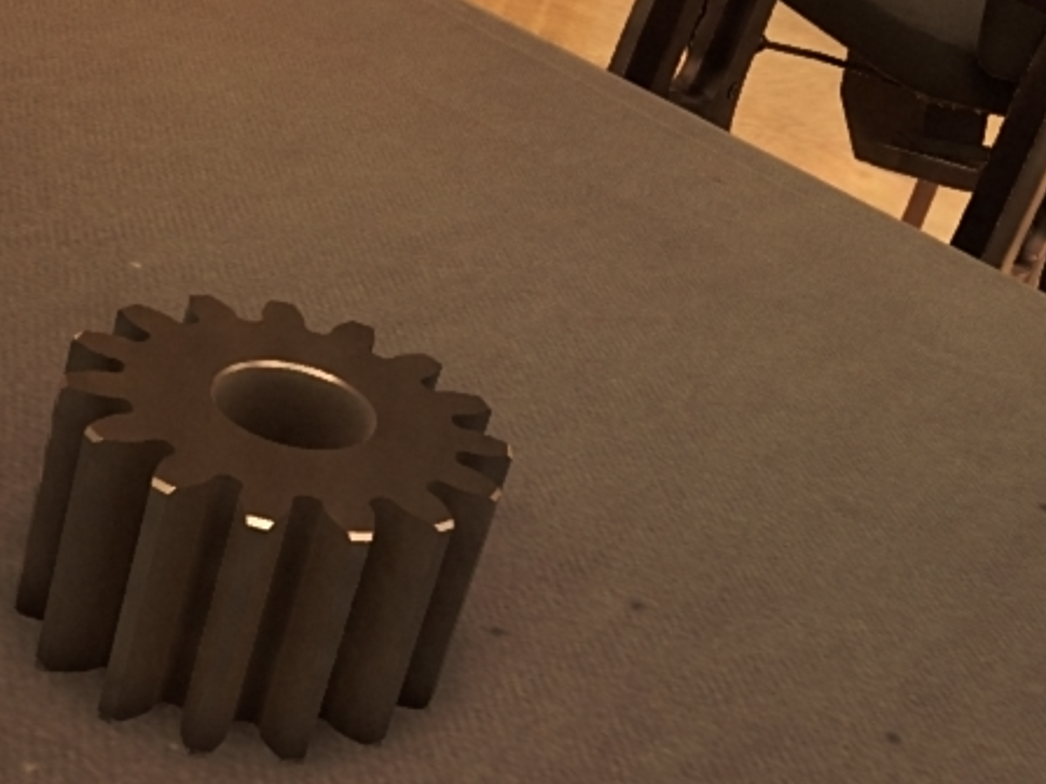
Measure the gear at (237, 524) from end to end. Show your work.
Actual size ≈ 4.1 cm
Opposite edges: (42, 463), (467, 596)
Apparent size = sqrt((467 - 42)^2 + (596 - 463)^2) = 445 px
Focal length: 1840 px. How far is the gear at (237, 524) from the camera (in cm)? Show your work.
Distance from the camera = focal length * actual size / apparent size = 1840 * 4.1 / 445 = 17.0 cm
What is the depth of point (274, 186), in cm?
28.0
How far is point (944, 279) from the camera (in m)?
0.340
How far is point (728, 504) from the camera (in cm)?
23.7
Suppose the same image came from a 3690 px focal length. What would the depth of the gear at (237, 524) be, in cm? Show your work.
Distance from the camera = focal length * actual size / apparent size = 3690 * 4.1 / 445 = 34.0 cm
